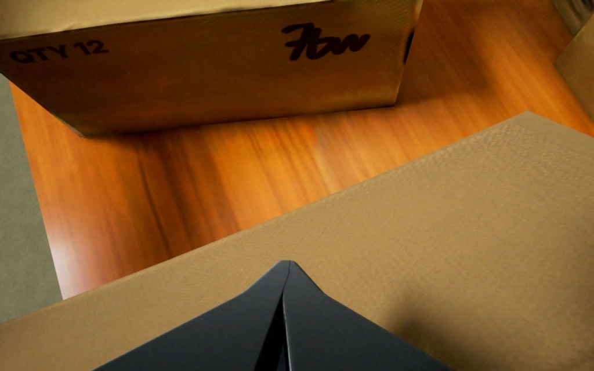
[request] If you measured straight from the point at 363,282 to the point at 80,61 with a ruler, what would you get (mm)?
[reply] About 269 mm.
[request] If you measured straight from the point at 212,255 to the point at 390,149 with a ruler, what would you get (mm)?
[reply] About 249 mm.
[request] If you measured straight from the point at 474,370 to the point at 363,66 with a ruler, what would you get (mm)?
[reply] About 290 mm.
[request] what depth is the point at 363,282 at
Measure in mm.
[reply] About 188 mm.
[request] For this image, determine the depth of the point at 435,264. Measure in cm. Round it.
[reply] About 18 cm.
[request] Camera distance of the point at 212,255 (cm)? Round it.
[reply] About 24 cm.
